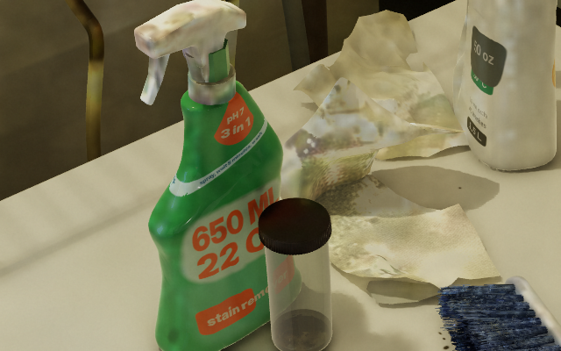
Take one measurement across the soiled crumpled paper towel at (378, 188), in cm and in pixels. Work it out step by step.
Actual size ~ 17.1 cm
Edge pixels: (353, 83), (406, 302)
Apparent size = sqrt((406 - 353)**2 + (302 - 83)**2) = 225 px
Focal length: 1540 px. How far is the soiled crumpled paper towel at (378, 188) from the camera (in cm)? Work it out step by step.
Distance = focal length * actual size / apparent size = 1540 * 17.1 / 225 = 117.0 cm
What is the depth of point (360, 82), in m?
1.330
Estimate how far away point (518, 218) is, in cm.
121.4
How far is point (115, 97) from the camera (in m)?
1.684
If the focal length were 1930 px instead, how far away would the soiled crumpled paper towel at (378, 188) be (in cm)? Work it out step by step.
Distance = focal length * actual size / apparent size = 1930 * 17.1 / 225 = 146.7 cm
